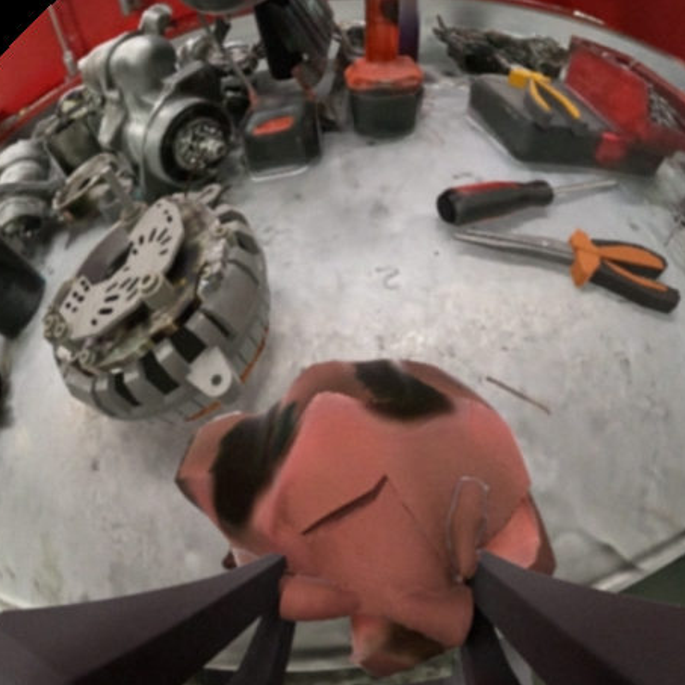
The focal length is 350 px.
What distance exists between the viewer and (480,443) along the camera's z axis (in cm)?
8.3

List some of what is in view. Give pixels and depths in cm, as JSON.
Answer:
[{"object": "red parts bin", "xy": [613, 77], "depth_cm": 20.7}, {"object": "grey starter motor", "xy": [136, 126], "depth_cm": 24.8}, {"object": "grey alternator housing", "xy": [153, 307], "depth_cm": 13.3}, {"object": "black starter barrel", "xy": [5, 289], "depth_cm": 22.4}, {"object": "red rag", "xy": [448, 475], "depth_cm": 7.6}]

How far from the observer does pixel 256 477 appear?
83mm

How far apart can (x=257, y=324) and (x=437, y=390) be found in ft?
0.353

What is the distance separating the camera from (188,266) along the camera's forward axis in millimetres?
144

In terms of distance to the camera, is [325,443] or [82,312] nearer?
[325,443]

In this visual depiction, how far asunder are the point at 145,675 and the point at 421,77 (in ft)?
1.233

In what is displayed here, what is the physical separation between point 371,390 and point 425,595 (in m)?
0.058

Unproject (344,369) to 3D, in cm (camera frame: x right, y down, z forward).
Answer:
(0.1, 0.9, 11.9)

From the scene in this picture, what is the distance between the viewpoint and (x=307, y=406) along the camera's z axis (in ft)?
0.317

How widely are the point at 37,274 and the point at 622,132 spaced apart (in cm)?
60.0

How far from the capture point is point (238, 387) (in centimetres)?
14.5

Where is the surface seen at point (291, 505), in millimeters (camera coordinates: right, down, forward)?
(-13, 38, 77)

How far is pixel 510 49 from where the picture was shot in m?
0.366

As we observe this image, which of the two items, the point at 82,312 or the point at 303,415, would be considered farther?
the point at 82,312

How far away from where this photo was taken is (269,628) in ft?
0.203

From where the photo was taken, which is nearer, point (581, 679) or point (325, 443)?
point (581, 679)

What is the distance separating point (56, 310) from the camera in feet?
0.485
